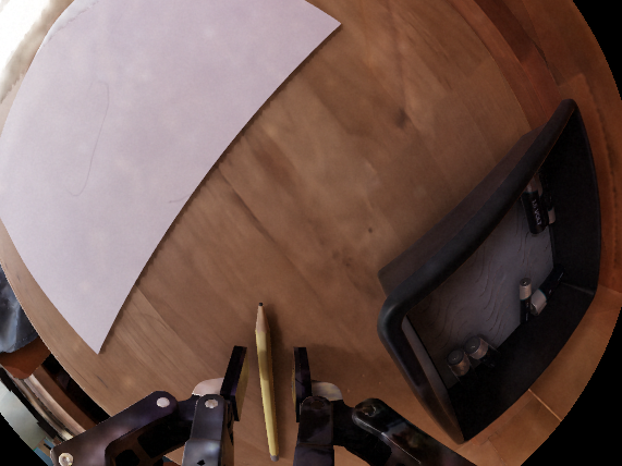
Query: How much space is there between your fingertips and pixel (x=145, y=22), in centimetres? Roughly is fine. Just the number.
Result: 21
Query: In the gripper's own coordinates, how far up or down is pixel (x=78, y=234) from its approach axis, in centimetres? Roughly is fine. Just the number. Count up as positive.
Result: 6
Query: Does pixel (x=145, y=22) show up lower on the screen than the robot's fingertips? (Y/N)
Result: N
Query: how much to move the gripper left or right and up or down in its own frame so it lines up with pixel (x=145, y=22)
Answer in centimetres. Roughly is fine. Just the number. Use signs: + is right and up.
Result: [-8, 20]
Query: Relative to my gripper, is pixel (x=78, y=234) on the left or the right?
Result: left
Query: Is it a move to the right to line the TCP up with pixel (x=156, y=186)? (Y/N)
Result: N
